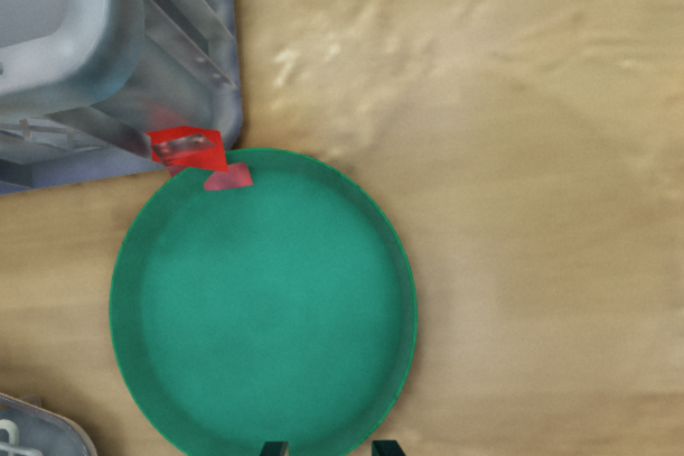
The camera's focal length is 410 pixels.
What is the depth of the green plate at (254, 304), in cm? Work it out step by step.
Actual size ≈ 18.6 cm
Opposite edges: (108, 313), (417, 313)
Apparent size = 417 - 108 = 309 px
Depth = focal length · actual size / apparent size = 410 · 18.6 / 309 = 24.7 cm
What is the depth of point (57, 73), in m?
0.144
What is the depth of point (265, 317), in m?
0.249
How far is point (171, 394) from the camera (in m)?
0.263
